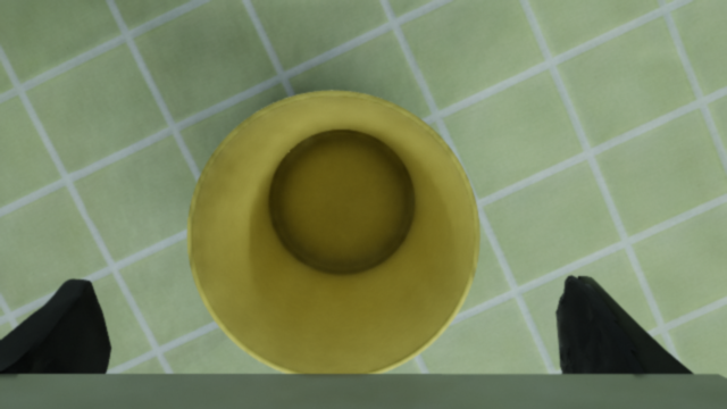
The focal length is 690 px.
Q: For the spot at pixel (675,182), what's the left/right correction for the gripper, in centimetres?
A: right: 13.2
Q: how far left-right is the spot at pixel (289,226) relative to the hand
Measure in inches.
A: left: 0.9
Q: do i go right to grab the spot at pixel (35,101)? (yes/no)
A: No.
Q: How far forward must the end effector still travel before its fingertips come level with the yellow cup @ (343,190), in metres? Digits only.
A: 0.101
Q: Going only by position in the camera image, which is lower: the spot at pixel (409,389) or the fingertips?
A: The spot at pixel (409,389).
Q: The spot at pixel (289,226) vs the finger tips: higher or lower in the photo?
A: Higher.
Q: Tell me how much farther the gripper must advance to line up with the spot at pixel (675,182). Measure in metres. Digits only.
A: 0.122
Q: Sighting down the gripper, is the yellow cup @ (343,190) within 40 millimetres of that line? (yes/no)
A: Yes.
